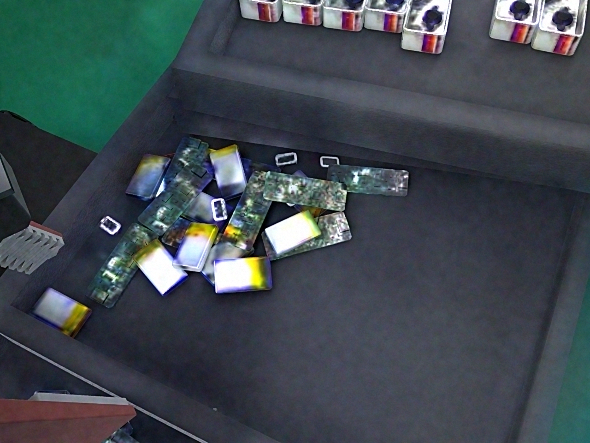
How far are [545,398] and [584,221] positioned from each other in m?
0.10

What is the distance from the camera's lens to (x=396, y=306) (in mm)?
331

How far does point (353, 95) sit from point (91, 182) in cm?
16.6

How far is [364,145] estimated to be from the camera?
0.31m

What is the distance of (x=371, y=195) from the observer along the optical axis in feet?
1.20

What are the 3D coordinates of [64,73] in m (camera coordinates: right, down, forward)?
(-0.529, -0.341, 1.374)

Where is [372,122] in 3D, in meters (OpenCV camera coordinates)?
(0.038, -0.049, 0.296)

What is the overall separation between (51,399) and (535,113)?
0.839 ft

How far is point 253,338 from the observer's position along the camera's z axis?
326 mm

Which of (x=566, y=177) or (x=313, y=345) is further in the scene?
(x=313, y=345)

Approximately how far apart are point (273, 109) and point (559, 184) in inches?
5.84

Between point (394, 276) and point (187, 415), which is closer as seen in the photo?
point (187, 415)

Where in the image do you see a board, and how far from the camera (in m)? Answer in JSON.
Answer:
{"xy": [388, 179], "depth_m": 0.367}

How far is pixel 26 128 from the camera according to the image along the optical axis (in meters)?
0.90

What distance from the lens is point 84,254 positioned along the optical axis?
14.02 inches

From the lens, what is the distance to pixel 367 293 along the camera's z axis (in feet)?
1.10

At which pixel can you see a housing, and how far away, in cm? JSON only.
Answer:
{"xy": [419, 33], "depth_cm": 31.6}

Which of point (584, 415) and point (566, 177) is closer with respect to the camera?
point (566, 177)

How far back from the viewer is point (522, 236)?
13.72 inches
